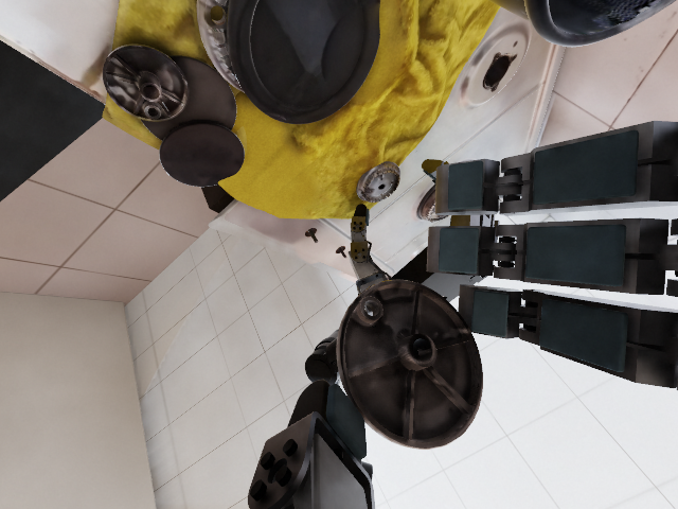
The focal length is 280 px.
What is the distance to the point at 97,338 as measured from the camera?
137.1 cm

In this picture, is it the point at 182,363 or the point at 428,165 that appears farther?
the point at 182,363

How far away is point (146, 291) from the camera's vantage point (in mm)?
1589

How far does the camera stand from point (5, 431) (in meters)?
0.962

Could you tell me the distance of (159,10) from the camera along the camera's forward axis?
0.181 meters

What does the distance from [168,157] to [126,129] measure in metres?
0.034

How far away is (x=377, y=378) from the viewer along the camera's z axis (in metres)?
0.123

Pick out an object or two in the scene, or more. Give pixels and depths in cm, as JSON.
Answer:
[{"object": "black burner cap", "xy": [192, 152], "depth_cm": 25.5}]

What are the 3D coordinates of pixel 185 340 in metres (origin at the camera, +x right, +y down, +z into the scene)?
(-0.744, 0.421, 1.355)

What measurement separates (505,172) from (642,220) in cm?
5.2

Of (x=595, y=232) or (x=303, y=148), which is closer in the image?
(x=595, y=232)

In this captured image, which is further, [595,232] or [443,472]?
[443,472]

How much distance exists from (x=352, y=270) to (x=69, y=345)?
1.432m

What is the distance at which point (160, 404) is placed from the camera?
1323mm

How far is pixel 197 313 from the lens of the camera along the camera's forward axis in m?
1.367

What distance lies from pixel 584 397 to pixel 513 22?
845 mm

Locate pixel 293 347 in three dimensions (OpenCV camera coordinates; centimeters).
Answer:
(-17.6, 36.6, 108.8)

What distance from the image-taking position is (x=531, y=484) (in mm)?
694
